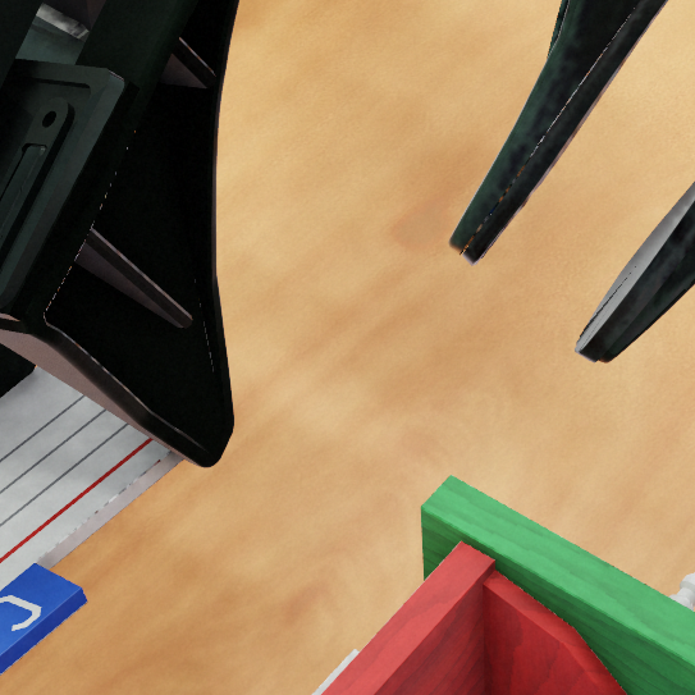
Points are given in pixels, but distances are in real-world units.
What's the distance between pixel <641, 118> and pixel <443, 426>? Answer: Roughly 5 inches
Pixel <544, 315> — depth? Answer: Roughly 25 inches
Please tell me the depth of pixel <641, 118> as seen from the camera. Answer: Roughly 27 inches
What's the camera depth reading for pixel <145, 600>? Answer: Roughly 23 inches
